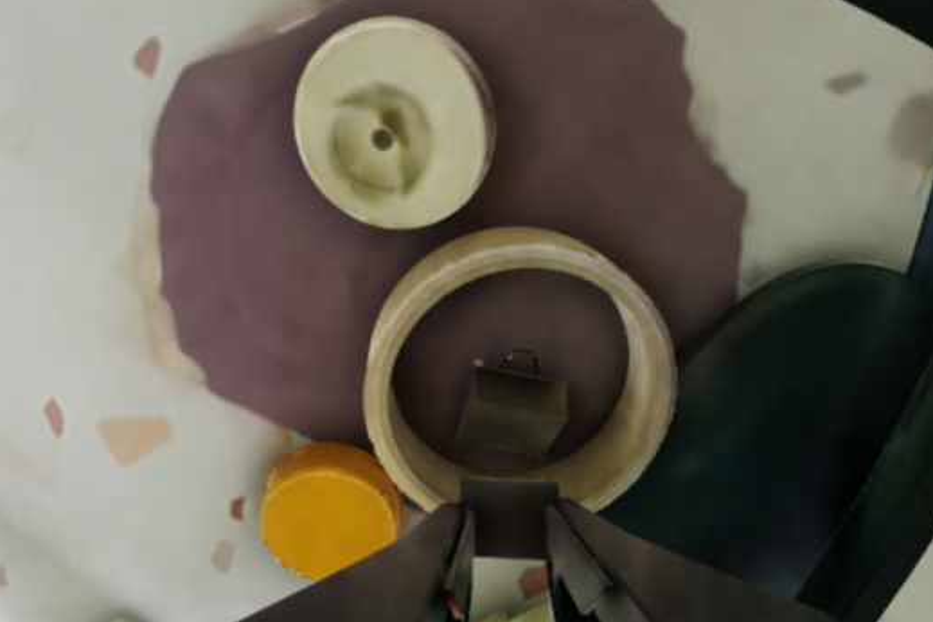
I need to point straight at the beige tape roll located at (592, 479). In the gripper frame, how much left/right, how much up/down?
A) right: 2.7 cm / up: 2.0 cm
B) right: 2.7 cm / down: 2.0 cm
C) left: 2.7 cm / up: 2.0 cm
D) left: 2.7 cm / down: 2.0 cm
B
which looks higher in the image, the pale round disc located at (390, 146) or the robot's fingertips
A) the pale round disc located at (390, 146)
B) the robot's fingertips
A
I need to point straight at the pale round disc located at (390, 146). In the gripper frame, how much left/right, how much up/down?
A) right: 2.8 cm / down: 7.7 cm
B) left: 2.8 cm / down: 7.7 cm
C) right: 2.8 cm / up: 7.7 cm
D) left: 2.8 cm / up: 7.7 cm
D
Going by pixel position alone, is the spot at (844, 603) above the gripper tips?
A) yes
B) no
B
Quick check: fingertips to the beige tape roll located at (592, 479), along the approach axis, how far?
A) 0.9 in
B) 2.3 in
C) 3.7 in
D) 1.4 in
B
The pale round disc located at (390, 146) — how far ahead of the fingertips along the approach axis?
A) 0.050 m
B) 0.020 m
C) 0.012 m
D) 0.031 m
A
